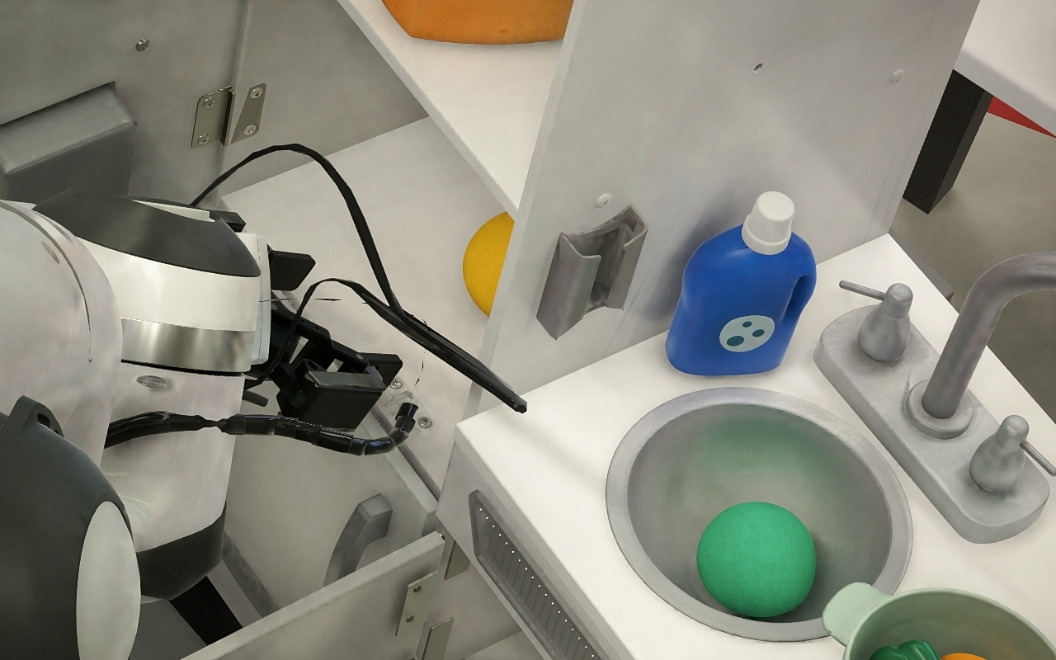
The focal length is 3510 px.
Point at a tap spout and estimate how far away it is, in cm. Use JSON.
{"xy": [945, 384], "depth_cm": 186.6}
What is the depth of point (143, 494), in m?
1.56
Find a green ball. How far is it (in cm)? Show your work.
Pixel: (774, 558)
Opposite edges: (696, 559), (815, 559)
Apparent span = 815 − 696 = 119 px
Real span ≈ 6.4 cm
Distance = focal length × real span / apparent span = 3510 × 6.4 / 119 = 188.8 cm
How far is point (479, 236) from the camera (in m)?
2.00
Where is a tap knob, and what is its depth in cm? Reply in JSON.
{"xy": [998, 476], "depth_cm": 185.5}
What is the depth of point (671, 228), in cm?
183.6
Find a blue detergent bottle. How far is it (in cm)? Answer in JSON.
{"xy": [753, 326], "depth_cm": 187.1}
